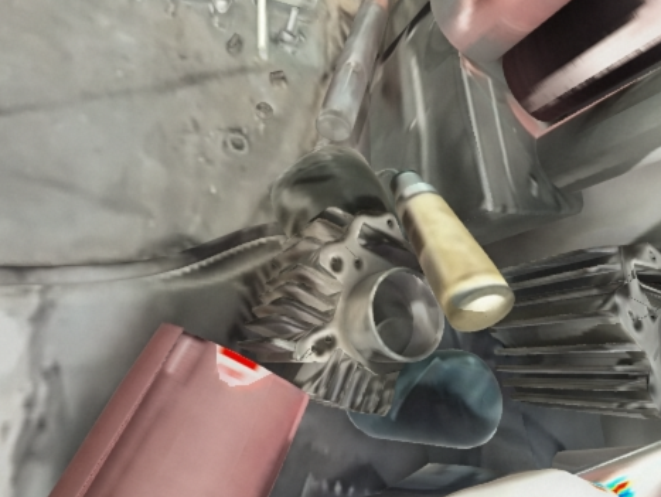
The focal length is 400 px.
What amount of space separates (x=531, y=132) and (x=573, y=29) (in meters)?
0.070

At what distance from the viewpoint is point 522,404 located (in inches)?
9.61

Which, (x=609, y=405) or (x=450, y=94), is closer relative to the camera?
(x=609, y=405)

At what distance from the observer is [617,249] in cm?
20.3

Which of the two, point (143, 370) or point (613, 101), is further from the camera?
point (613, 101)

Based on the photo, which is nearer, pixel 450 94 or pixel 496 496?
pixel 496 496

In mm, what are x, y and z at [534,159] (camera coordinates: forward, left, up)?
(281, -146, 64)

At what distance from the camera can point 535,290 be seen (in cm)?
23.9

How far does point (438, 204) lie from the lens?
0.241 m

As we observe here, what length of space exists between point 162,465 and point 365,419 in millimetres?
127

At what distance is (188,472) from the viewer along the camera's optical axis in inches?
7.00

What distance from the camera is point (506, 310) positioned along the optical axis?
20.5cm

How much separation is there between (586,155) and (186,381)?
0.896 feet

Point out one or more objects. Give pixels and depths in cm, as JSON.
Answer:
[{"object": "grey metal cylinder block", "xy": [631, 300], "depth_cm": 19.5}, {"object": "cream yellow cylinder", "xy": [467, 295], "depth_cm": 19.2}]

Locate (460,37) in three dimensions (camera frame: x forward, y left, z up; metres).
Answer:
(0.266, -0.090, 0.146)

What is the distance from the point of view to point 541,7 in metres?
0.237

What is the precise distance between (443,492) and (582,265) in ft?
0.513

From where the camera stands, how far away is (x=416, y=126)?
0.302 metres
